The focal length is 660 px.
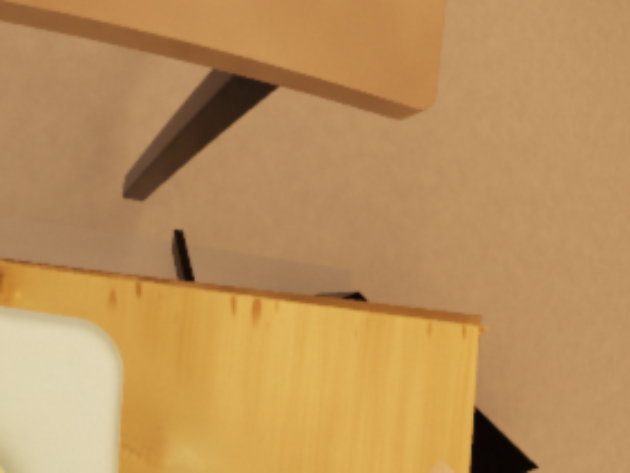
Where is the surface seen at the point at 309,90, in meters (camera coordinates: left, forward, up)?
(0.004, 0.306, 0.069)

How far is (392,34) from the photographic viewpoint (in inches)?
12.21

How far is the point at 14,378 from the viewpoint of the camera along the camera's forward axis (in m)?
0.125

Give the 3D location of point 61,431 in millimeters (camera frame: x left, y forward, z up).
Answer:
(55, 128, -39)

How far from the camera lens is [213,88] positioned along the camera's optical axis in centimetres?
51.4

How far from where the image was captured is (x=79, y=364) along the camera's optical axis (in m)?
0.131

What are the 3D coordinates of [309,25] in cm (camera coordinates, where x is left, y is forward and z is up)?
(0.5, 29.1, 9.6)

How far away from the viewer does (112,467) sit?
0.132 meters

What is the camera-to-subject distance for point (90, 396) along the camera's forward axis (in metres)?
0.131

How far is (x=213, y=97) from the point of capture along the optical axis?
1.674 feet

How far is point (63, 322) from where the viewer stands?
0.134 m

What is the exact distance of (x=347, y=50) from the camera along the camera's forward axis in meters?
0.299
